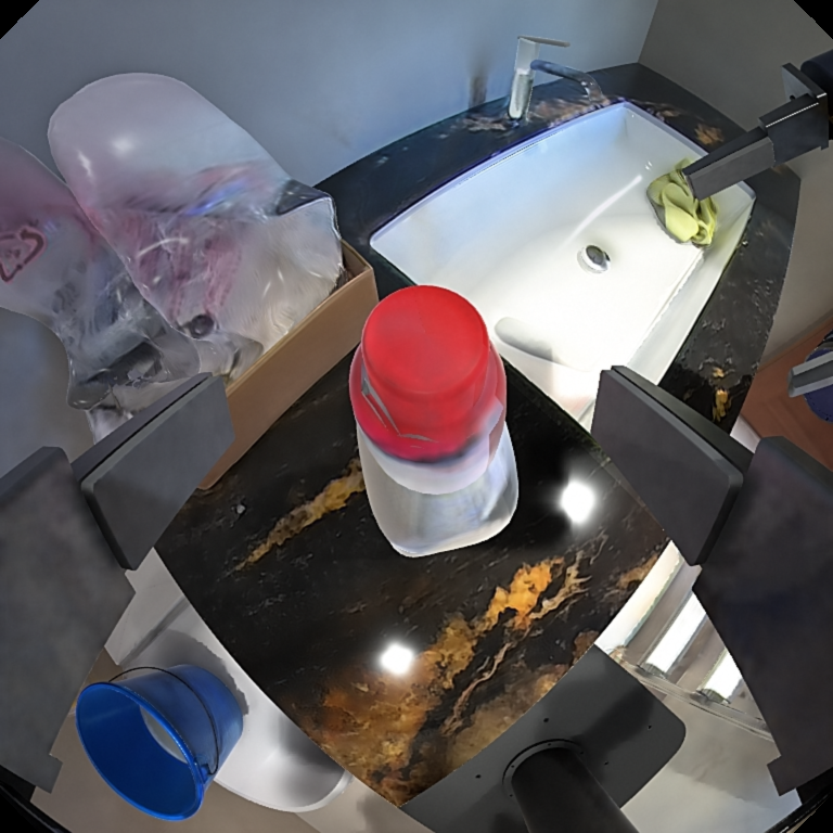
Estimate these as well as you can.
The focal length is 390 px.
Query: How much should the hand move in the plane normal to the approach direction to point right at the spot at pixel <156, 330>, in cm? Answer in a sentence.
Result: Move 21.1 centimeters left and 1.1 centimeters down.
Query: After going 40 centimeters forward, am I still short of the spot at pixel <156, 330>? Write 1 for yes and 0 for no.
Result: 0
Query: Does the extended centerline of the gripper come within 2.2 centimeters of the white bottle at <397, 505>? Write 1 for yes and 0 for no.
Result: 0
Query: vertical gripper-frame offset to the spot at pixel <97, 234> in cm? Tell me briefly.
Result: Estimate: 7.7 centimeters up.
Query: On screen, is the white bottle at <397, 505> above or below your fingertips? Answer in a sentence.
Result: In the image, the white bottle at <397, 505> is below the fingertips.
